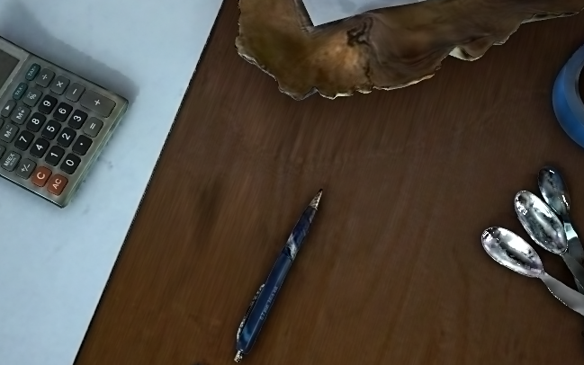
**Question:** How far back from the lens is the grey calculator at (35,122), in mm? Digits only.
**Answer:** 603

**Question:** Calculate the distance from the point at (489,346) to the grey calculator at (35,122). Measure in mm. Digits only.
**Answer:** 378

**Question:** Could you work out the distance between the point at (466,83) and the point at (227,123), in mm? Digits only.
**Answer:** 193

